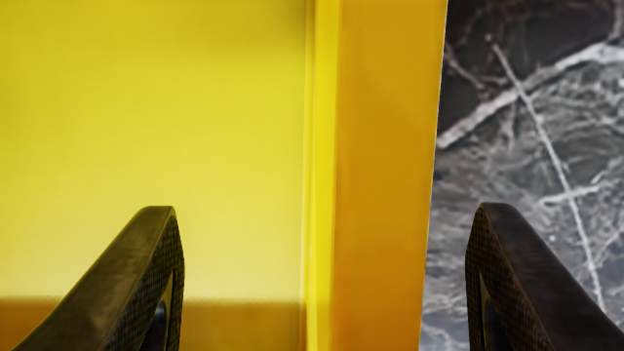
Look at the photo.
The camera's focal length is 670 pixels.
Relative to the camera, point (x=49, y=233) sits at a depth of 15.5 cm.
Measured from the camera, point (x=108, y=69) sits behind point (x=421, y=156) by 7.2 cm.
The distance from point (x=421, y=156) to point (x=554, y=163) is 9.6 cm.
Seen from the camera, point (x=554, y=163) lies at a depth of 15.5 cm.
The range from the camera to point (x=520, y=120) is 15.2 cm.
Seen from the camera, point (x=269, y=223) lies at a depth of 15.6 cm.
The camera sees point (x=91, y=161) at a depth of 15.0 cm.
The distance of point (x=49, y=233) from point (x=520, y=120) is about 11.1 cm.
